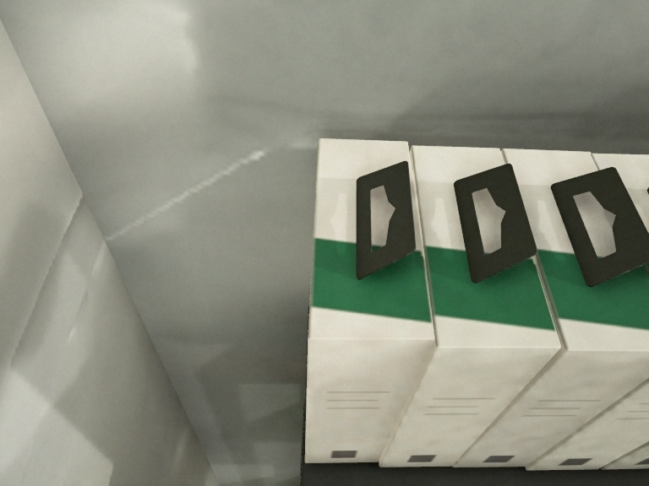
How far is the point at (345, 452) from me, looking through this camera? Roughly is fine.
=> Close to 27 cm.
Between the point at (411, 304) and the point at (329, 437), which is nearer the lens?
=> Closer: the point at (411, 304)
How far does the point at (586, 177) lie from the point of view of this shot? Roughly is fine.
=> The camera is 21 cm from the point at (586, 177).
